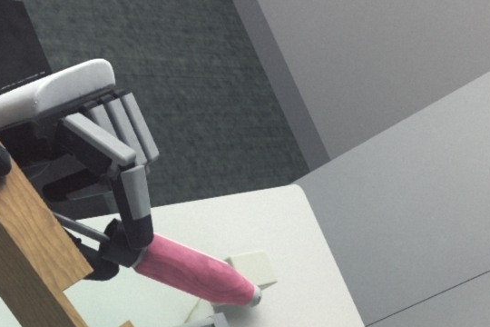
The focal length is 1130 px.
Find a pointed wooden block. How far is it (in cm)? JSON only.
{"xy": [24, 246], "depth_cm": 61.8}
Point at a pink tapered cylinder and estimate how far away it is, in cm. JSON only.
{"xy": [212, 277], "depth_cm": 69.4}
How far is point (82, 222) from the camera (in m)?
1.67
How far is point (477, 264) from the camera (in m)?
2.55
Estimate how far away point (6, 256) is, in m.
0.62
